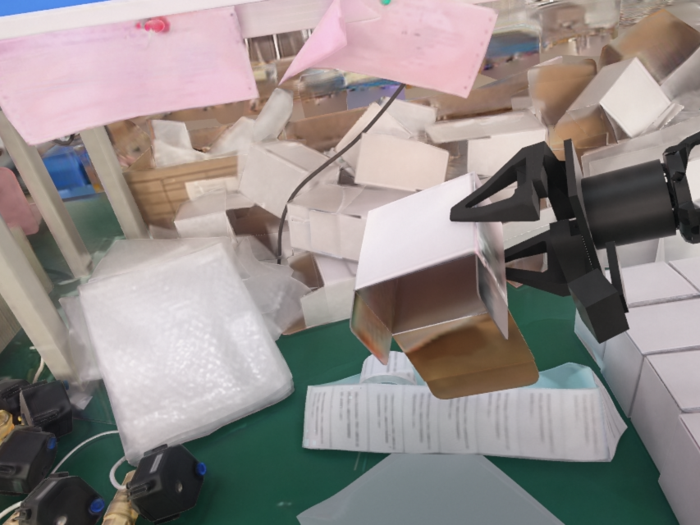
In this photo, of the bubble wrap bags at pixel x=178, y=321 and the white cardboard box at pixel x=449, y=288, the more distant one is the bubble wrap bags.
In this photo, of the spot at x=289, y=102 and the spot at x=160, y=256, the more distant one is the spot at x=289, y=102.
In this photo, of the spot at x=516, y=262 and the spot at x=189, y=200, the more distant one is the spot at x=189, y=200.
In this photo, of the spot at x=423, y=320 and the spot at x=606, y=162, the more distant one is the spot at x=606, y=162.
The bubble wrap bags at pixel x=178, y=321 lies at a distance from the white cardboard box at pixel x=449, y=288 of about 41.5 centimetres.
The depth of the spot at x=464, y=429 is 54.6 centimetres.
